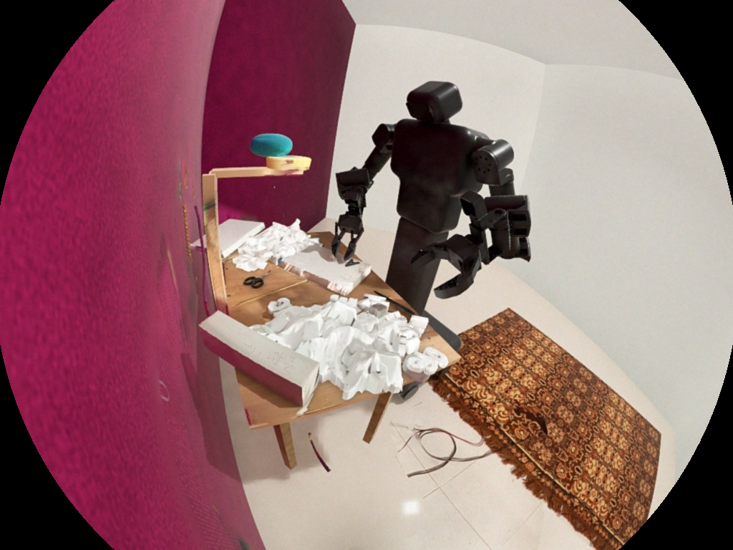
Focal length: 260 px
The real-world distance between the white rectangular slab seen at (331,276) and the long rectangular block seen at (270,370) is approximately 41 cm.
Measured from the camera, the farther of the thick white slab seen at (229,240) and the long rectangular block seen at (270,370) is the thick white slab.
The vector from the surface at (308,371) to the thick white slab seen at (229,240) has a length of 62 cm.
Between the surface at (295,182) and the white rectangular slab seen at (331,276), the nearer to the camera turns out to be the white rectangular slab seen at (331,276).
